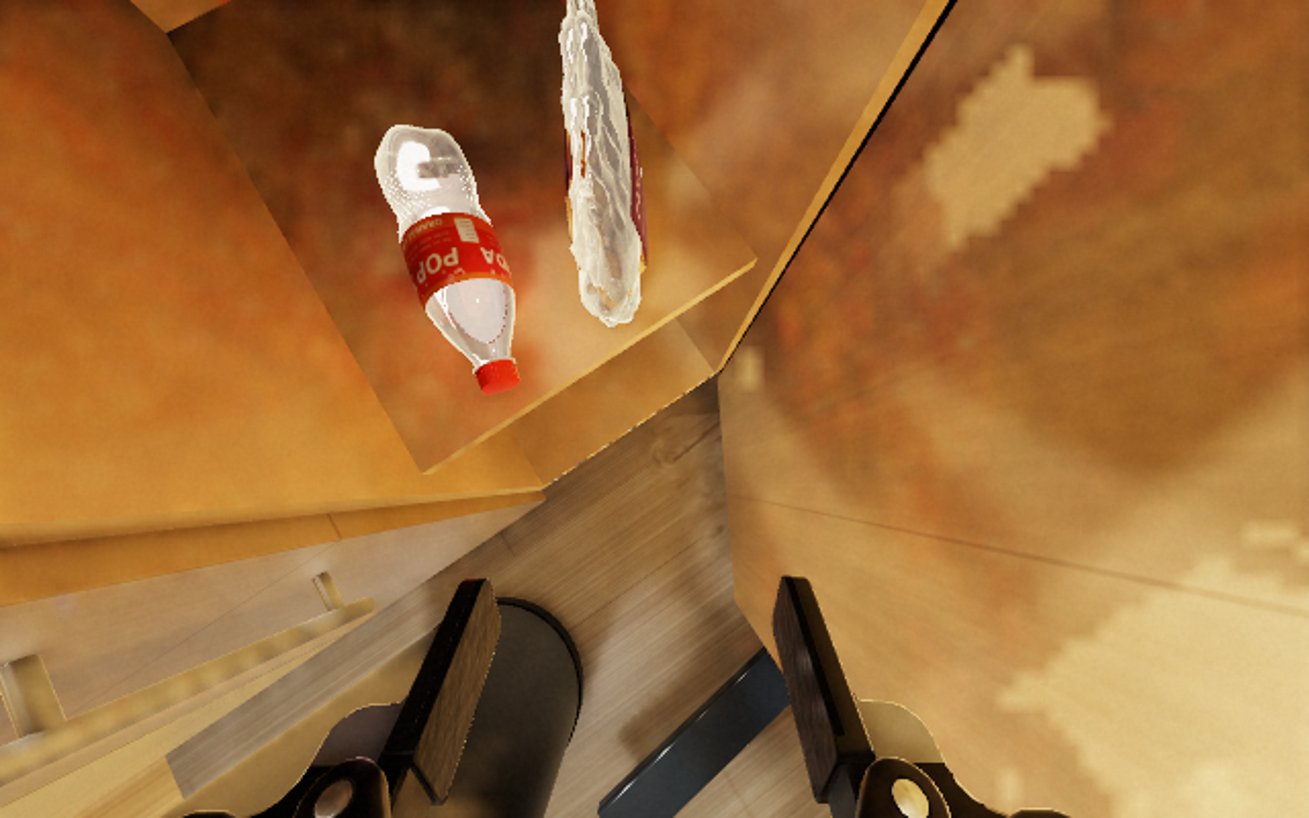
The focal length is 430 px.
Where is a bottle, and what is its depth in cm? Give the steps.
Position in the image: (428, 205)
Edges: (410, 127), (489, 361)
Size in the image = √((489 - 410)² + (361 - 127)²) = 247 px
Actual size ≈ 19.6 cm
Depth = focal length × actual size / size in the image = 430 × 19.6 / 247 = 34.1 cm
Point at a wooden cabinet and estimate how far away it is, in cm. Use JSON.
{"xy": [189, 616], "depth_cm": 21.4}
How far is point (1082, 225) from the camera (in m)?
0.12
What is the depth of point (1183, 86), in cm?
9.5
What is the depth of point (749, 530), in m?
0.57
